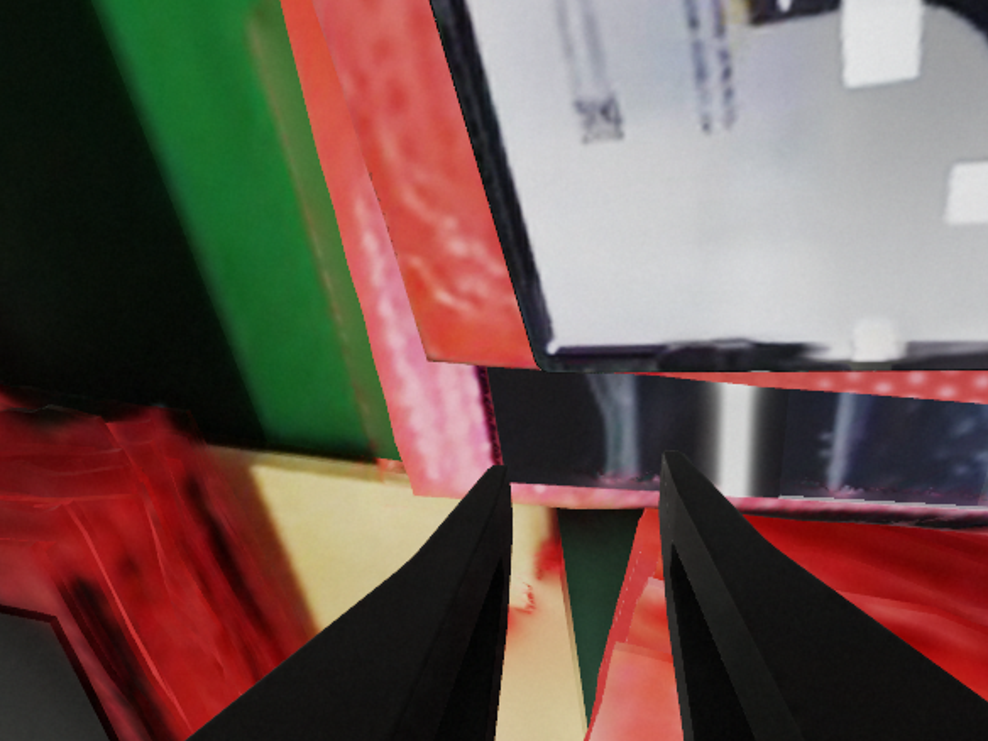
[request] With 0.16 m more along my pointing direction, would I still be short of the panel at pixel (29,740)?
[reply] no
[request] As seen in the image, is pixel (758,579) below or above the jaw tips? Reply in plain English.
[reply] Pixel (758,579) appears below the jaw tips in the image.
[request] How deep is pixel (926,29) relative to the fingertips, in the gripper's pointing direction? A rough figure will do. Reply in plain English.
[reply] Approximately 0.03 m.
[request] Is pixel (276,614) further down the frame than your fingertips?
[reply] Yes.
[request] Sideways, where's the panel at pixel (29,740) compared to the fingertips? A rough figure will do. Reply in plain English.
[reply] Approximately 0.28 m to the left.
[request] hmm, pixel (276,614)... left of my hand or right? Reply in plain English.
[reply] Left, as far as I can tell.
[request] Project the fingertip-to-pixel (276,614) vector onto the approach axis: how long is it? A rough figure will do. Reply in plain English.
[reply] Roughly 0.19 m ahead of the tips.
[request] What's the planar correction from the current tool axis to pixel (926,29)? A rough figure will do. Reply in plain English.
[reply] Go 0.05 m to the right and 0.07 m up.
